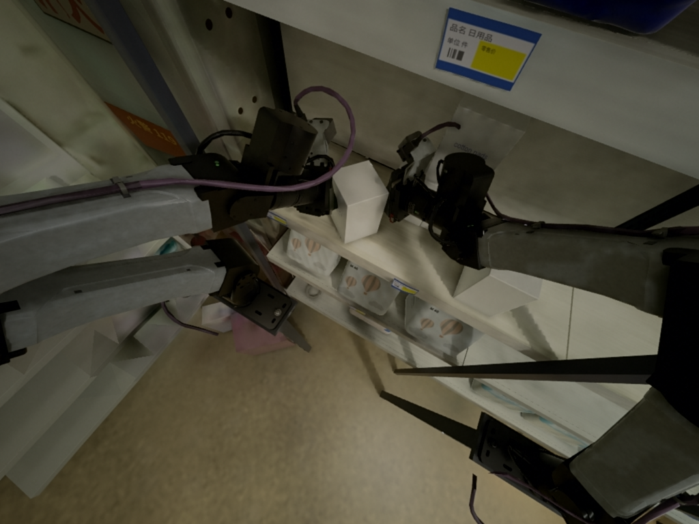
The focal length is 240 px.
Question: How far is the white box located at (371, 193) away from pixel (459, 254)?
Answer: 0.206 m

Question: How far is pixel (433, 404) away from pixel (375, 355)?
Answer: 0.500 m

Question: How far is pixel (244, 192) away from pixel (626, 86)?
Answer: 0.329 m

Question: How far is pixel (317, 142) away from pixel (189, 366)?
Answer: 1.900 m

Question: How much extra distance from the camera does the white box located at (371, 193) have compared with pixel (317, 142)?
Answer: 0.092 m

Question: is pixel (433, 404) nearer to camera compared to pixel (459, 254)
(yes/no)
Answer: No

